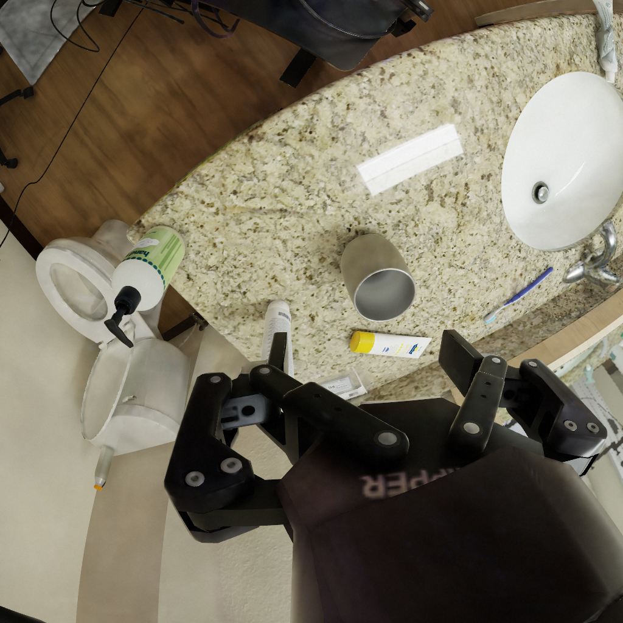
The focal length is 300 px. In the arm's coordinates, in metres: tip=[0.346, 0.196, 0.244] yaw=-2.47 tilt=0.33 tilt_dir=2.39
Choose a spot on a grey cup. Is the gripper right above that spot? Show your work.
Grey cup: pixel (382, 274)
Going straight down, the gripper lands at: (320, 195)
Offset right in the picture ≈ 0.093 m
Offset up in the picture ≈ -0.113 m
Picture right, in the arm's axes = (cos(yaw), sin(yaw)) = (cos(-2.47), sin(-2.47)) = (-0.783, -0.622)
Picture up, in the arm's axes = (-sin(yaw), cos(yaw)) = (0.622, -0.783)
Move = offset right × picture right + offset up × picture up = 0.093 × (-0.783, -0.622) + (-0.113) × (0.622, -0.783) = (-0.143, 0.031) m
Goal = tip + move = (0.346, 0.196) + (-0.143, 0.031) = (0.203, 0.227) m
Length of the move = √((-0.143)² + 0.031²) = 0.146 m
Lined up (within 0.02 m)? 0.146 ≥ 0.02, so no
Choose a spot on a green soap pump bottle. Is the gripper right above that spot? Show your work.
Green soap pump bottle: pixel (150, 256)
Going straight down, the gripper lands at: (320, 195)
Offset right in the picture ≈ -0.206 m
Offset up in the picture ≈ -0.029 m
Picture right, in the arm's axes = (cos(yaw), sin(yaw)) = (cos(-2.47), sin(-2.47)) = (-0.783, -0.622)
Picture up, in the arm's axes = (-sin(yaw), cos(yaw)) = (0.622, -0.783)
Move = offset right × picture right + offset up × picture up = -0.206 × (-0.783, -0.622) + (-0.029) × (0.622, -0.783) = (0.143, 0.151) m
Goal = tip + move = (0.346, 0.196) + (0.143, 0.151) = (0.489, 0.347) m
Length of the move = √(0.143² + 0.151²) = 0.208 m
Lined up (within 0.02 m)? 0.208 ≥ 0.02, so no
